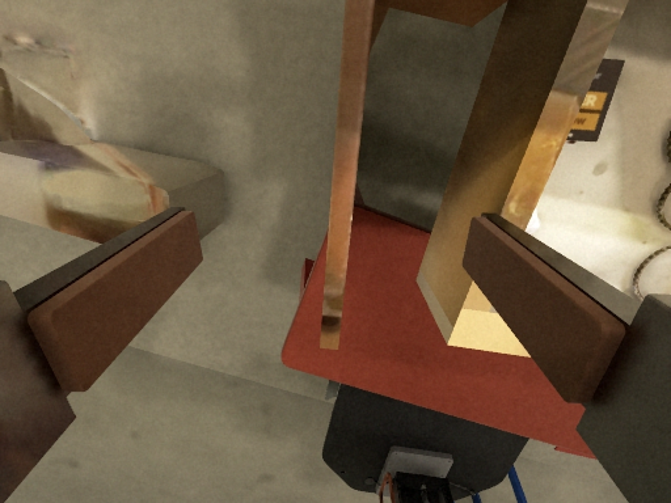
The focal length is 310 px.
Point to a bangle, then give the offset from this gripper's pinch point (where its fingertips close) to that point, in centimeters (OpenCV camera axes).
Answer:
(640,269), offset (28.6, 2.0, 20.3)

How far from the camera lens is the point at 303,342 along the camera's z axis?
22.10 inches

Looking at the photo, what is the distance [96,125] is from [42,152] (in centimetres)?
26.5

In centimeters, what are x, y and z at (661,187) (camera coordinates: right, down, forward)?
(27.9, -5.4, 26.4)

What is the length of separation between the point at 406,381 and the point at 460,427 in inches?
13.50

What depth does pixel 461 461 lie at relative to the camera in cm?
84.6

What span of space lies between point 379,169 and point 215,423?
46.10 inches

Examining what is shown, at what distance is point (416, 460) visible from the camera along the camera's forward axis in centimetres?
82.4

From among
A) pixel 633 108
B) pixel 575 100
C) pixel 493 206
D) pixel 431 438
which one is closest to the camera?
pixel 575 100

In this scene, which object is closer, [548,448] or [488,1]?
[488,1]

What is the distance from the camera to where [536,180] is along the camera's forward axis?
0.178 m

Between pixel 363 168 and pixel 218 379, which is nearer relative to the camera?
pixel 363 168

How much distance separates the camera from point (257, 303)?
103.0 centimetres

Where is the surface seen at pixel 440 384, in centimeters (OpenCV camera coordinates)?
(20.3, 25.7, 59.5)

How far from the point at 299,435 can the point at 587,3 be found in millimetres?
1446

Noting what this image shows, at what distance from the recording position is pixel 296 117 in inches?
32.05

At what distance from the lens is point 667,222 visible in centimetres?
27.6

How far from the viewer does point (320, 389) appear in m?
1.171
